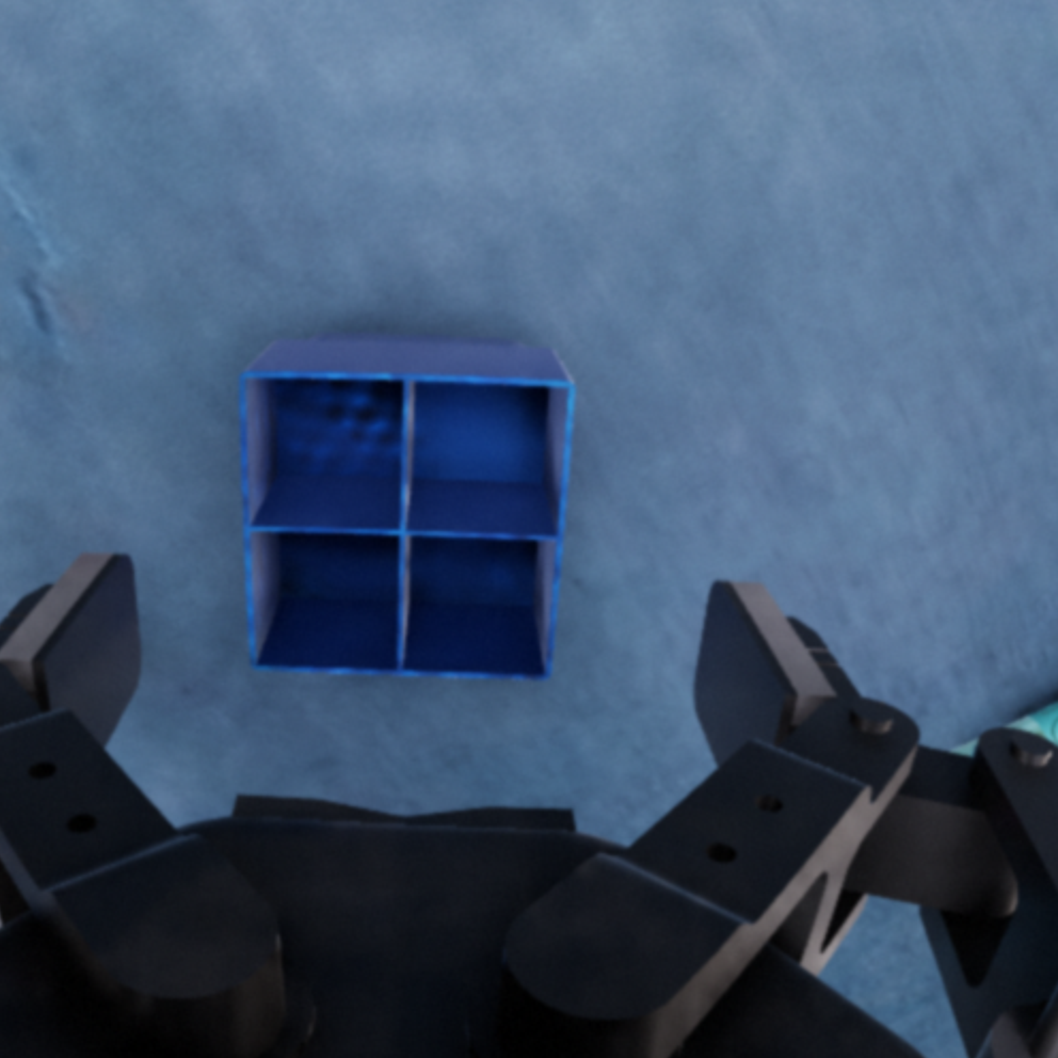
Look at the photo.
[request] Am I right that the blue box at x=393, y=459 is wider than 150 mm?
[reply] no
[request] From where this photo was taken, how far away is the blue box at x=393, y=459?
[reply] Around 230 mm.
